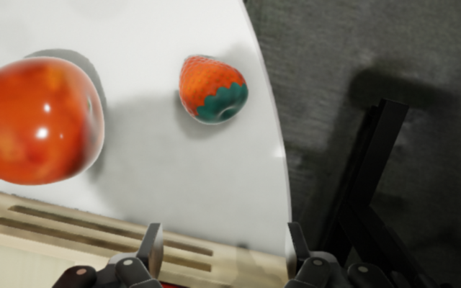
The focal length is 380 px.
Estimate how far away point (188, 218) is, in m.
0.297
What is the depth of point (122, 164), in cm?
28.6
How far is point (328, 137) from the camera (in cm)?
103.7
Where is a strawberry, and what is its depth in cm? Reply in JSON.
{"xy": [227, 92], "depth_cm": 23.1}
